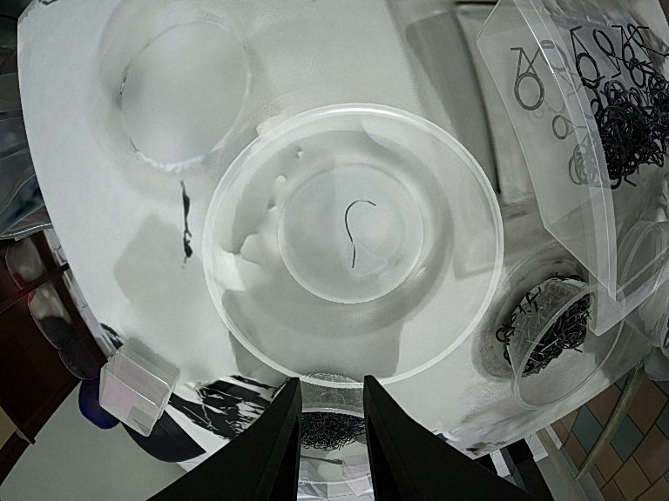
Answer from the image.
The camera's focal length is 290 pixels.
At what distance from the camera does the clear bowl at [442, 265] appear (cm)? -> Around 13.4 centimeters
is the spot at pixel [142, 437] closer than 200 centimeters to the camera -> Yes
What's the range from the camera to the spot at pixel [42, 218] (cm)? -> Around 32.1 centimeters
